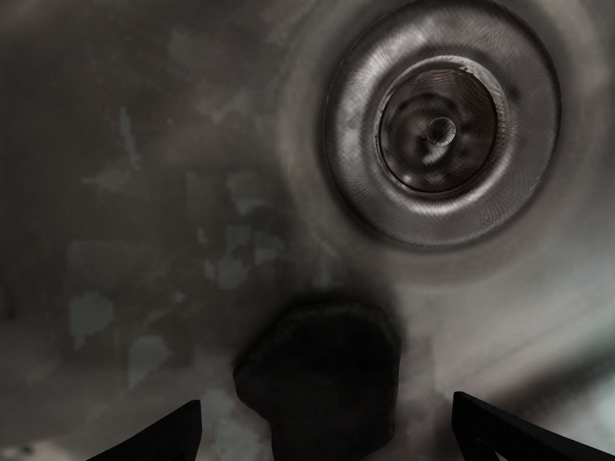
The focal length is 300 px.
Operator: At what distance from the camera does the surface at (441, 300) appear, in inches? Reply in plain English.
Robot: Relative to the camera, the surface at (441, 300) sits at a depth of 5.1 in.
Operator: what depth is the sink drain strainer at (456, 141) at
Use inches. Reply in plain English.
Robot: The sink drain strainer at (456, 141) appears at a camera distance of 5.3 in.
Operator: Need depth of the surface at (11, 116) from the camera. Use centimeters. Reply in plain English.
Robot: The surface at (11, 116) has a depth from the camera of 10.5 cm.
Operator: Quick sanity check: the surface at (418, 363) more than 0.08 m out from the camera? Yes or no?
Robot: Yes
